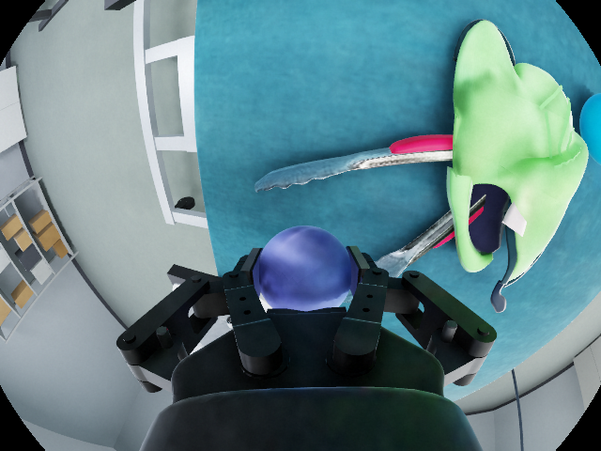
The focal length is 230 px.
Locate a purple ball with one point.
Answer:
(290, 281)

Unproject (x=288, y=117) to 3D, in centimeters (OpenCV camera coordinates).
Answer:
(-0.9, -7.9, 15.9)

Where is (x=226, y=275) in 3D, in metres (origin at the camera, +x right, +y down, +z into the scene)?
(-0.037, 0.025, 0.111)

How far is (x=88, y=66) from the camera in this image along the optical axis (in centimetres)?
76.3

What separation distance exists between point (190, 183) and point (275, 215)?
1.088m

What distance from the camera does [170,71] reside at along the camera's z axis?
2.560 feet

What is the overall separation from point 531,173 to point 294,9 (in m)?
0.183

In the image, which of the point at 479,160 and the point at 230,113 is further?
the point at 230,113

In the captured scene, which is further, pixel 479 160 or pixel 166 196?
pixel 166 196

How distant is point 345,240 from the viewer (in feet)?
0.702

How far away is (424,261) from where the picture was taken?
20.8 centimetres

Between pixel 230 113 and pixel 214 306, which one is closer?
pixel 214 306

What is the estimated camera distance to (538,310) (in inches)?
8.37

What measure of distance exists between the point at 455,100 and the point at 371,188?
0.309 feet

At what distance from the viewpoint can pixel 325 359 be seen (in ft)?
0.199

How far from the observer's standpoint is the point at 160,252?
1574 mm

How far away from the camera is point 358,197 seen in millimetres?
186

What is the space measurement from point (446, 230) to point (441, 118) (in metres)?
0.085
